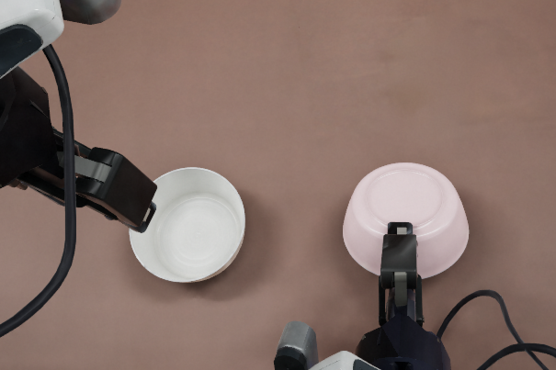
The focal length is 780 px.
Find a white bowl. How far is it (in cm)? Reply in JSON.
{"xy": [203, 239], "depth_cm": 81.3}
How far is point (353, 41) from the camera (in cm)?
86.2
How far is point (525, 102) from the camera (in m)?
0.80
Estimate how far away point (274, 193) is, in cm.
81.9
